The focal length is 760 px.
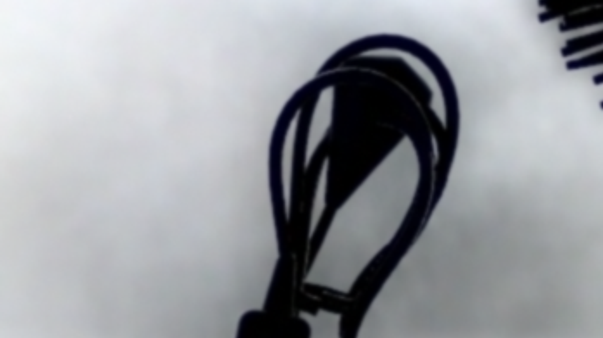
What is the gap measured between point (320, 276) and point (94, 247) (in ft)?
0.188

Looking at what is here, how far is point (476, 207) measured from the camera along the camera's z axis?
18.6cm

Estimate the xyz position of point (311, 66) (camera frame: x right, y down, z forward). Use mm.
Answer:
(3, -24, 180)

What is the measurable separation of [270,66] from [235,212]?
0.122 ft

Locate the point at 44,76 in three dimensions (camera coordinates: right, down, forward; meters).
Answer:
(-0.061, -0.022, 0.183)

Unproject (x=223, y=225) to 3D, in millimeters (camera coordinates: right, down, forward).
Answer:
(-19, 14, 190)

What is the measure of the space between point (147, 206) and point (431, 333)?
79 millimetres

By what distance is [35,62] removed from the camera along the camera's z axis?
0.599ft

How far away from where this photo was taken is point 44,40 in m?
0.181

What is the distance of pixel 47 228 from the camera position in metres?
0.192

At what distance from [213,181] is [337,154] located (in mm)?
42

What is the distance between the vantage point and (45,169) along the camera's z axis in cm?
18.8

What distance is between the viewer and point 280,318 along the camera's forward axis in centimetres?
15.2

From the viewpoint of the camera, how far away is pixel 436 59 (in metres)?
0.152

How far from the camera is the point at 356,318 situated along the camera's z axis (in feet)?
0.519

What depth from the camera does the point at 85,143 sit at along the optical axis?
186 mm
